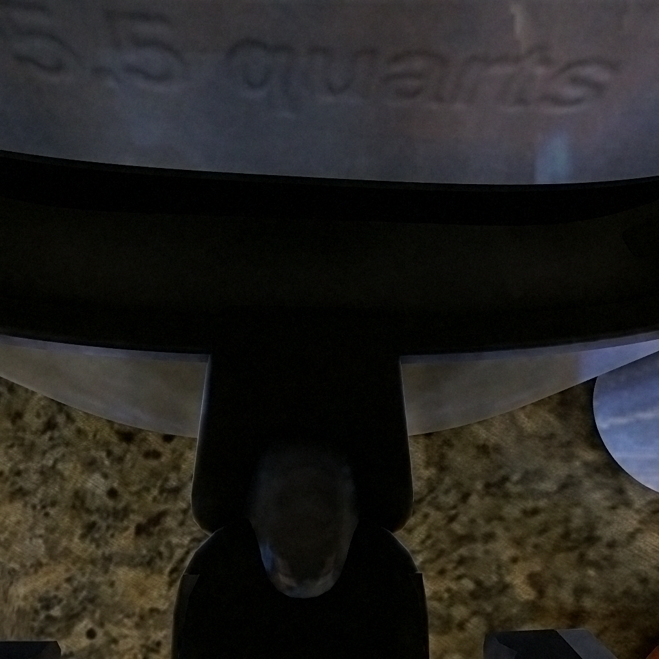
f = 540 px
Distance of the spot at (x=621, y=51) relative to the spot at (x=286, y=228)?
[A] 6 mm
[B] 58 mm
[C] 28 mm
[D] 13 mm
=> B
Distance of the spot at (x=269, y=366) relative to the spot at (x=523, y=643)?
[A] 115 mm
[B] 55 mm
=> B
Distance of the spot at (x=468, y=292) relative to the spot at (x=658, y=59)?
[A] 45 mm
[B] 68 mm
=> A
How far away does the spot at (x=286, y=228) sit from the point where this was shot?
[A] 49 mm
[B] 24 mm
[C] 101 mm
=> C
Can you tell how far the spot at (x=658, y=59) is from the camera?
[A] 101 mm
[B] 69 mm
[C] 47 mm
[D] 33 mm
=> B
